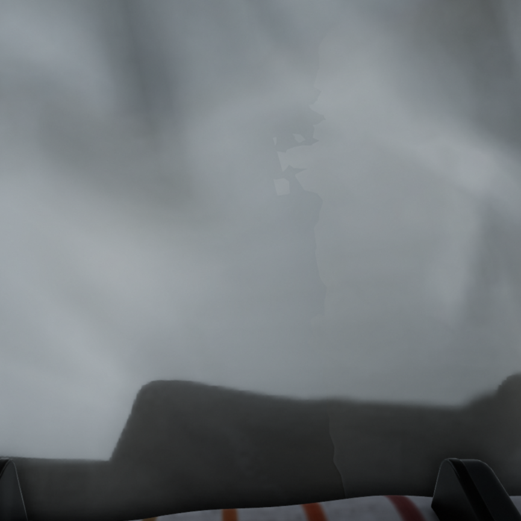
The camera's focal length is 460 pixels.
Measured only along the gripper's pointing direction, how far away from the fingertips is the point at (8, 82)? about 0.060 metres
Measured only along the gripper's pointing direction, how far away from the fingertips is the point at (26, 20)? about 0.063 metres
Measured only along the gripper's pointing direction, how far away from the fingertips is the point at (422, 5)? about 0.053 metres
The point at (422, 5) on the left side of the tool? no
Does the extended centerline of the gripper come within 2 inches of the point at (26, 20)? no
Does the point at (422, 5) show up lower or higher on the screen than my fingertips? higher
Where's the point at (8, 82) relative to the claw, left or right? left
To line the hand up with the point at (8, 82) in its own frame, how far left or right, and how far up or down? 0.056 metres left, 0.066 metres up
